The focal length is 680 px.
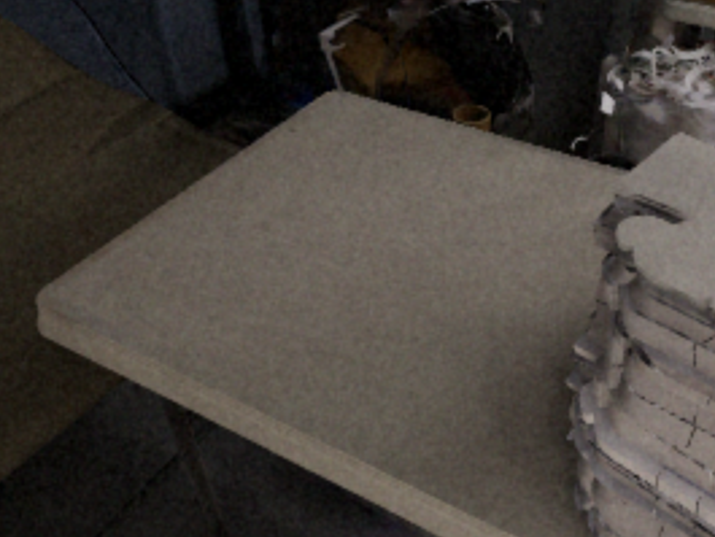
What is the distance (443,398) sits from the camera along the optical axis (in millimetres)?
721

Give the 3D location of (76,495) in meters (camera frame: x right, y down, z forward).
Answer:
(-0.527, 0.440, 1.557)

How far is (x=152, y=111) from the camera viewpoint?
1738 mm

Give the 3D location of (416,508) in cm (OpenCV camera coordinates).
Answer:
(7.0, 22.0, 66.4)

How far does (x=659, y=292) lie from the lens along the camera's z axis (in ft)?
1.398

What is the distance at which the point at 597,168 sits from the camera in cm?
99.3

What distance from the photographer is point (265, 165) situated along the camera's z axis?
1.065m

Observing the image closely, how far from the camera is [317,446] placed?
70.9 cm

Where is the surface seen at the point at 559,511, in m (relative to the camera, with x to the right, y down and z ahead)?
(0.195, 0.216, 0.617)

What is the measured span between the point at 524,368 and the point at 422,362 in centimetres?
11.3

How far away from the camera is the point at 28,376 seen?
121.9 centimetres

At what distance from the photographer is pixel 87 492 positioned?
1558 millimetres

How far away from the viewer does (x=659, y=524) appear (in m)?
0.518
